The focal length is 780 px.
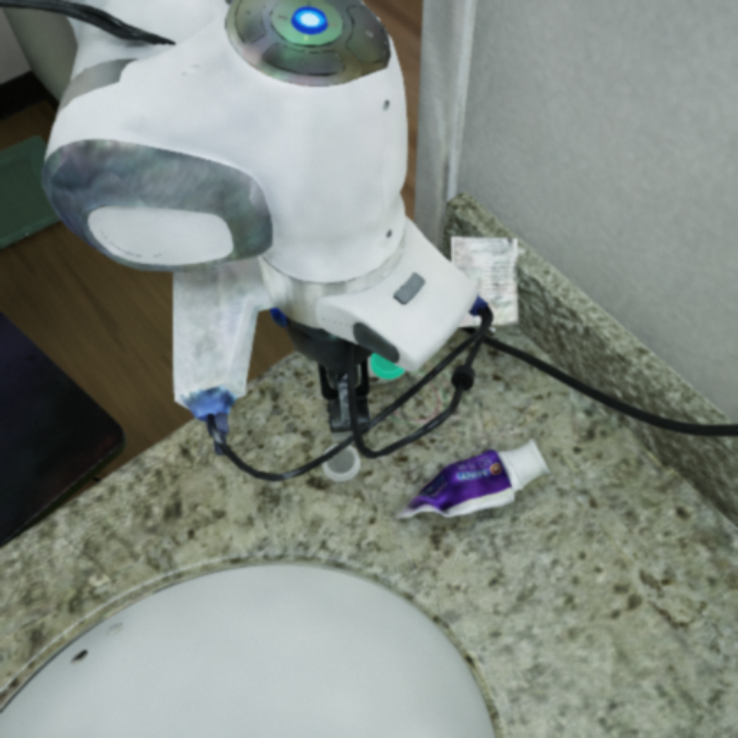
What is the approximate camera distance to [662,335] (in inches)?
22.89

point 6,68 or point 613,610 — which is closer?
point 613,610

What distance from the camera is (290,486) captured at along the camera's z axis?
0.63 metres

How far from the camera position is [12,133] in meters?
2.06

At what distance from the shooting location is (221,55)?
1.074 ft

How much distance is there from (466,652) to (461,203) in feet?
1.20

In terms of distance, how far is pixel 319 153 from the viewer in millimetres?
344

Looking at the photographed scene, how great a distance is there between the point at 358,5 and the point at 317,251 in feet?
0.39

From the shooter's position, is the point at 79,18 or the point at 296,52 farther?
the point at 79,18

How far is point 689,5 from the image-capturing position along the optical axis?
410 mm

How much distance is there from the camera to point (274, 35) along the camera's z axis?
12.81 inches

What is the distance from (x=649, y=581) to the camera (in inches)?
23.13

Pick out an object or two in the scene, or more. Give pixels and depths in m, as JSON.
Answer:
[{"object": "power cord", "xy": [666, 424], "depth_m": 0.454}, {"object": "purple toothpaste tube", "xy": [453, 486], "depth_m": 0.611}]

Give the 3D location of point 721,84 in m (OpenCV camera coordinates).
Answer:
(0.190, -0.154, 0.422)

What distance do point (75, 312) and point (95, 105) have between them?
1.50 m

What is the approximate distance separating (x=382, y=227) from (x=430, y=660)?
0.38 m

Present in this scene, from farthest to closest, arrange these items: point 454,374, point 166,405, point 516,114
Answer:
point 166,405
point 516,114
point 454,374

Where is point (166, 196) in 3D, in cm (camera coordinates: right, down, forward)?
(-9.1, -7.8, 35.3)
